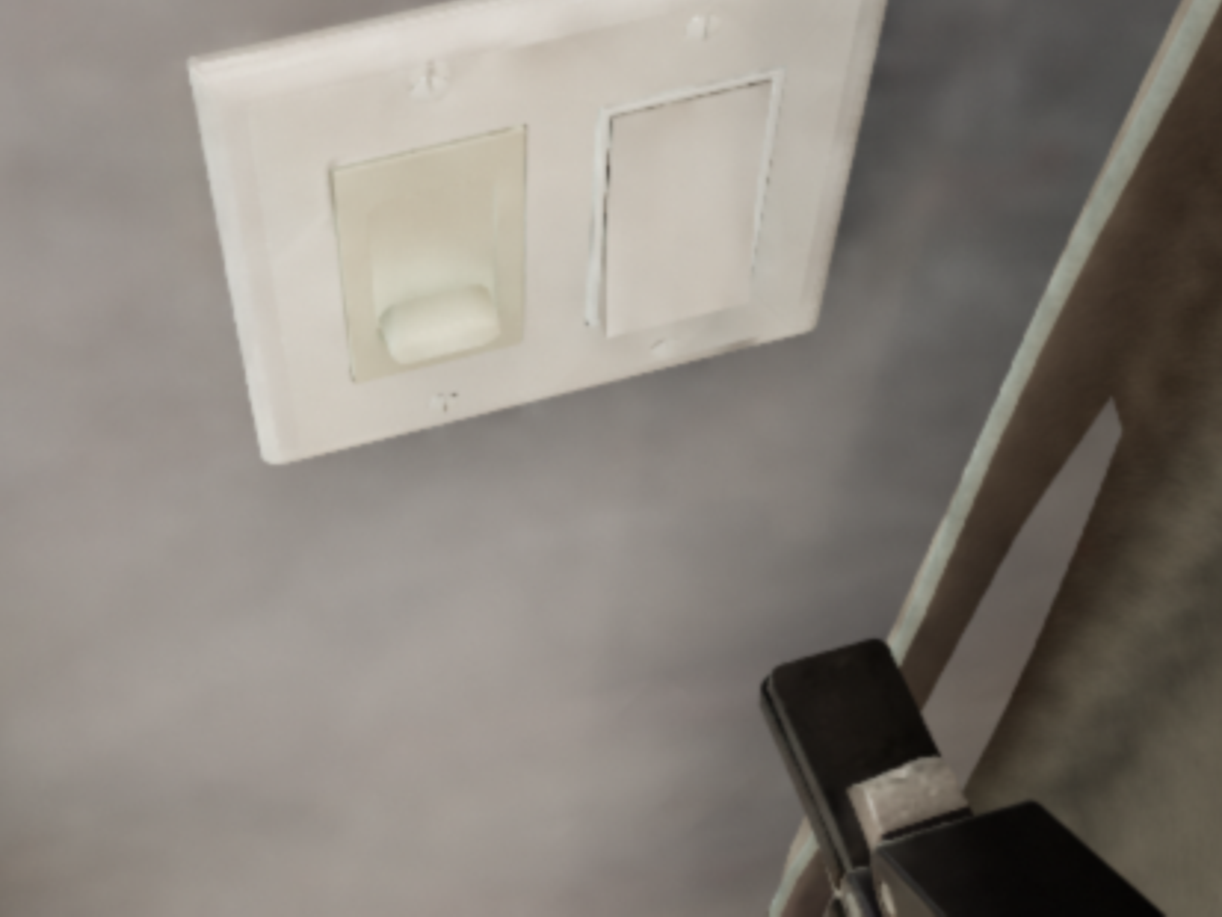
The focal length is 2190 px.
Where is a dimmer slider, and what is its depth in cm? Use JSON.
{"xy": [424, 338], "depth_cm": 39.4}
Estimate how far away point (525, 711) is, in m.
0.586
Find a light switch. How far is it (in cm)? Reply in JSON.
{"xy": [696, 164], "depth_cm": 38.5}
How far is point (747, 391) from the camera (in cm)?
47.5
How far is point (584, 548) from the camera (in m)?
0.515
